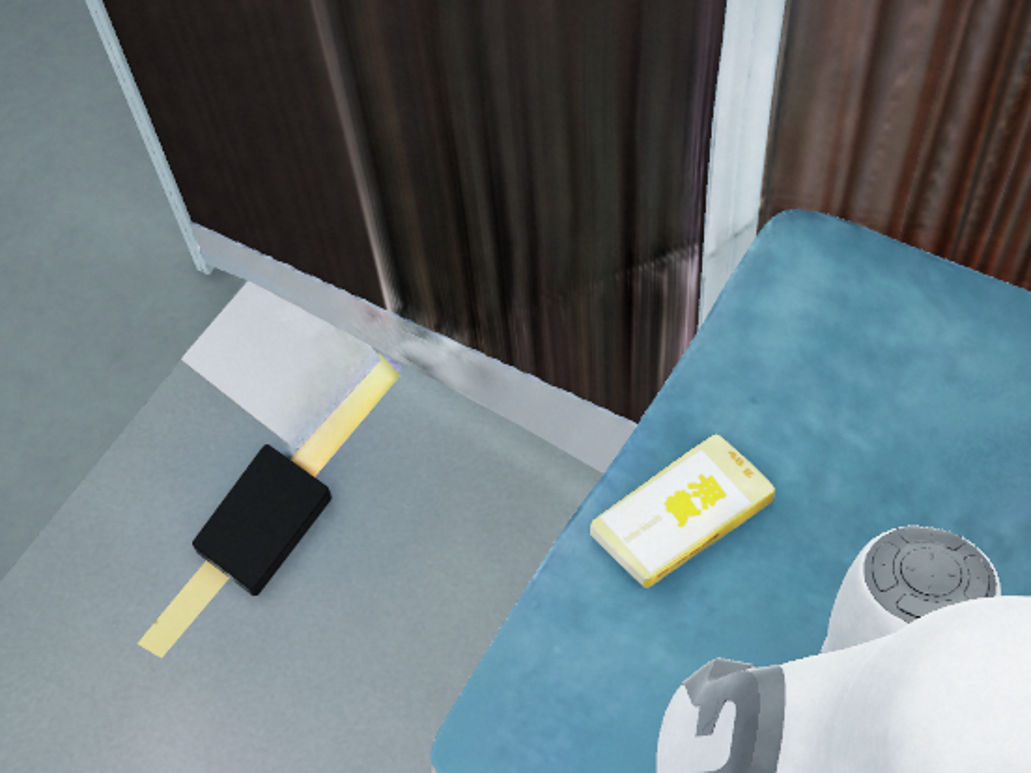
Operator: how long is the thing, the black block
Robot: 0.20 meters.
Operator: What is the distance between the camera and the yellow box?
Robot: 1.21 meters.
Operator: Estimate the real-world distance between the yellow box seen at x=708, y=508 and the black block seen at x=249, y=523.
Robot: 1.04 meters.
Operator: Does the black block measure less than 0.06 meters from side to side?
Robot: No.
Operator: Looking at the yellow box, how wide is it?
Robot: 0.08 meters.
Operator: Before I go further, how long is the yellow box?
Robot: 0.15 meters.
